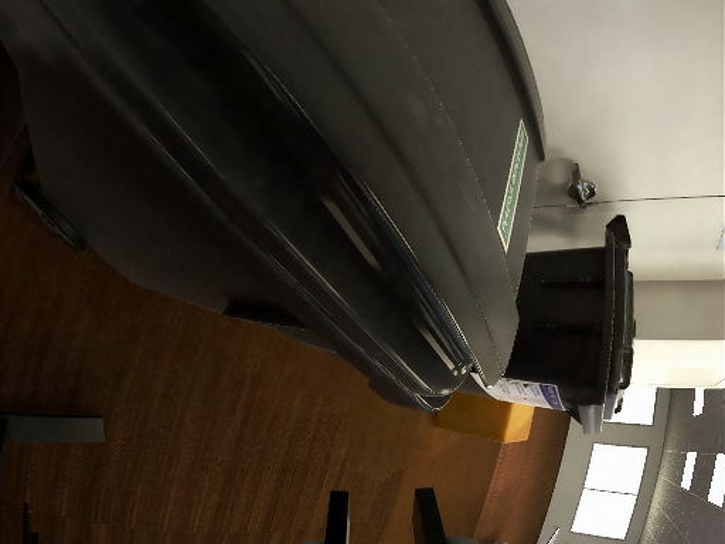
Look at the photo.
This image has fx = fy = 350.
Measured from the camera, the farther of the spot at x=405, y=57 and the spot at x=85, y=309 is the spot at x=85, y=309.
In the real scene, the spot at x=94, y=337 and the spot at x=722, y=142 are separated by 1632 mm, point to point.
From the lens, the spot at x=560, y=398 is about 784 mm away.
The camera sees the spot at x=198, y=452 at a depth of 925 mm.
Seen from the camera, the spot at x=722, y=142 lies at a depth of 483 mm.
The photo places the spot at x=94, y=337 at a depth of 723 mm.
The actual distance between the spot at x=198, y=452 and the spot at x=603, y=123 is close to 1425 mm.
